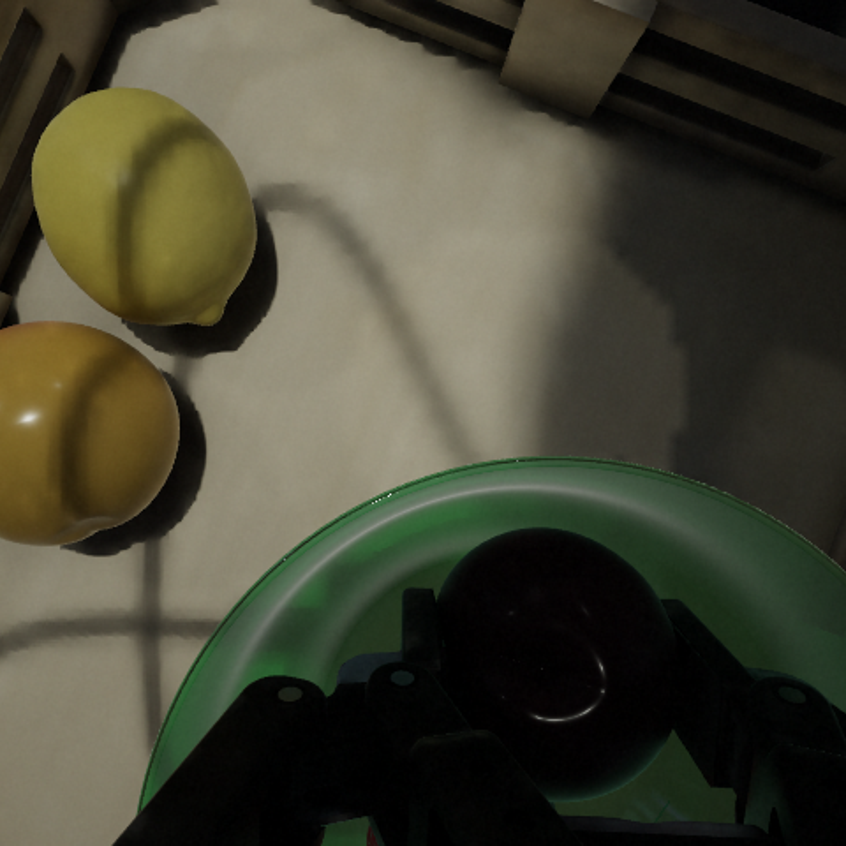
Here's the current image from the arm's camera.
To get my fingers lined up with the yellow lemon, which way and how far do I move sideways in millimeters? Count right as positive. -100
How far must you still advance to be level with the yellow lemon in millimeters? 11
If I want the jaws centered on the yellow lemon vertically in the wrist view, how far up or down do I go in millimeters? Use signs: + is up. 96
